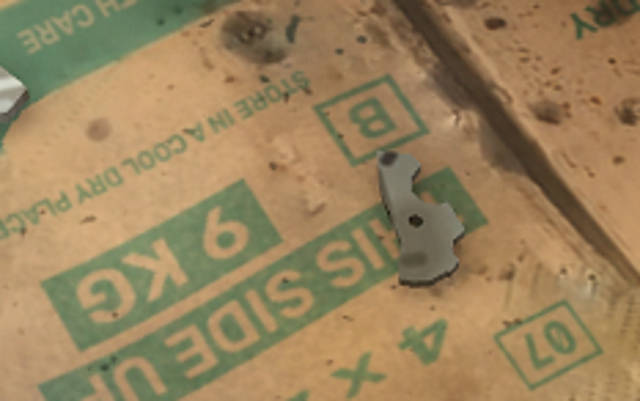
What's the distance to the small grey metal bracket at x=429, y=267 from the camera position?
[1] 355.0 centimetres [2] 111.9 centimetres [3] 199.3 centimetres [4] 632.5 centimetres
2
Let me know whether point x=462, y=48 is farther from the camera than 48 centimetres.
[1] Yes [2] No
1
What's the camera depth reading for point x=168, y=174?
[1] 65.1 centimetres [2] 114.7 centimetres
2
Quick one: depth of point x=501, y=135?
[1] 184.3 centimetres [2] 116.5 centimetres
2
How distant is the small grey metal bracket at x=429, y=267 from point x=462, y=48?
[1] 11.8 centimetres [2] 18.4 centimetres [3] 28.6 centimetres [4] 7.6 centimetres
1
